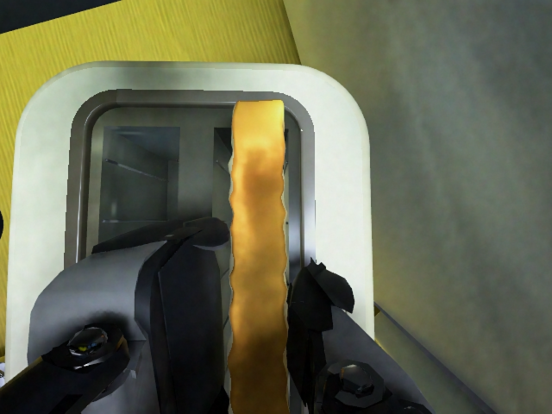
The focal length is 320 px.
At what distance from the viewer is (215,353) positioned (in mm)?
84

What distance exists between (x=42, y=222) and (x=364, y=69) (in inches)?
5.40

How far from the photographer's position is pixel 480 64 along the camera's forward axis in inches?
2.78

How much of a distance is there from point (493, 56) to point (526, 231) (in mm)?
40

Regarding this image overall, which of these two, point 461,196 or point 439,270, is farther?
point 439,270

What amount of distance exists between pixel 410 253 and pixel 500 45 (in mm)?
100

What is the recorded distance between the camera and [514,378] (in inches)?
3.73

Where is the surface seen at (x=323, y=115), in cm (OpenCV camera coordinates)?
(1.7, -3.3, 11.2)

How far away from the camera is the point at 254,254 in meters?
0.079

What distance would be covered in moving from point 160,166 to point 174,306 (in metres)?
0.124

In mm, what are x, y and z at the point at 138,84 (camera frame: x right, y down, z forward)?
(-48, -43, 113)

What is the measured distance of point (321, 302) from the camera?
80mm

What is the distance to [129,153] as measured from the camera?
137mm

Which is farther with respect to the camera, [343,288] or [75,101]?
[75,101]

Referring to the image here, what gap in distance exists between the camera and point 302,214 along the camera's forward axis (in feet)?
0.364

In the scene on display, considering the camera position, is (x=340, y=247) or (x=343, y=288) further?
(x=340, y=247)

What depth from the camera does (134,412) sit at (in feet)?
0.162
